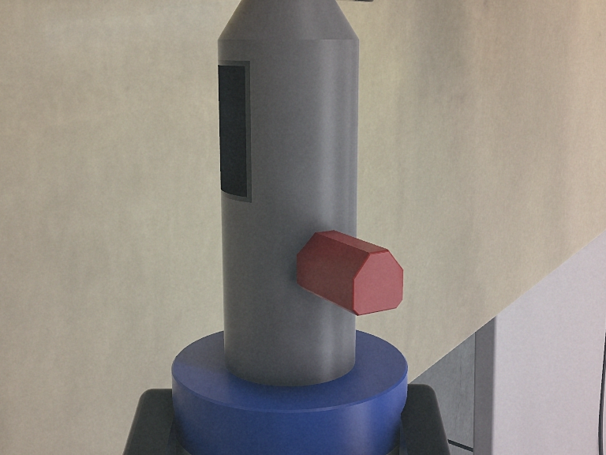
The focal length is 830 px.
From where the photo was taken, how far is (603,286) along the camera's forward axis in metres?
1.148

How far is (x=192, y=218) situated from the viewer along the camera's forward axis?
286 mm

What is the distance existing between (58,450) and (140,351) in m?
0.040

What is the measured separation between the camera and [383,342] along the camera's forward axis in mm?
135

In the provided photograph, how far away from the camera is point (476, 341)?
87.7 centimetres

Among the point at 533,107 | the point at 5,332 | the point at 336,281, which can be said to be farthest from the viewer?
the point at 533,107

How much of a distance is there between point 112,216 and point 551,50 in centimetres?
36.7

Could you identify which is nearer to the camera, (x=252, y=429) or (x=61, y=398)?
(x=252, y=429)

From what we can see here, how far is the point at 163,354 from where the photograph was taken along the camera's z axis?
0.928 feet

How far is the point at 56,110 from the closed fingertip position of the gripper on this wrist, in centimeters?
13.7

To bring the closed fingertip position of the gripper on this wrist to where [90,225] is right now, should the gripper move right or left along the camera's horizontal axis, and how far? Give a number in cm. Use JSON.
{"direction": "left", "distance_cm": 6.2}

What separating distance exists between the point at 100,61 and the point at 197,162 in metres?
0.053

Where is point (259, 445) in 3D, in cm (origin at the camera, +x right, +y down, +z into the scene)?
(-0.6, 2.9, 11.1)

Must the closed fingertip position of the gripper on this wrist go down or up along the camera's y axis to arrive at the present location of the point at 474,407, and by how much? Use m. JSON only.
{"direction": "down", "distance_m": 0.162}

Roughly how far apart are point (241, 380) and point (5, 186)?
0.132 metres

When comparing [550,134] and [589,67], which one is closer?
[550,134]

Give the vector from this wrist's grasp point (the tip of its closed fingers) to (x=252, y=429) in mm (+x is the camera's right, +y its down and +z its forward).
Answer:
(-4, -6, -24)

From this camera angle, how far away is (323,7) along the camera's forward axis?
111 mm

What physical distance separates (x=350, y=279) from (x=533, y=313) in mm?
880

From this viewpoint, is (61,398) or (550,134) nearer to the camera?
(61,398)

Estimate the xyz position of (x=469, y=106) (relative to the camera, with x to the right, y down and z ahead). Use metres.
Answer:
(0.089, -0.065, 0.446)

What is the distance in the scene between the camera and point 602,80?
62.0 cm

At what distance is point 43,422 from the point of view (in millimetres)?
246

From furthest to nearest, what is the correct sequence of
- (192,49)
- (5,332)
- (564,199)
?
(564,199) > (192,49) > (5,332)

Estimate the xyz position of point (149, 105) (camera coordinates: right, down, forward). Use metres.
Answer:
(-0.049, -0.039, 0.263)

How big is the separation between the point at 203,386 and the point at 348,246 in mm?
30

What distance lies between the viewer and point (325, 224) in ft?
0.374
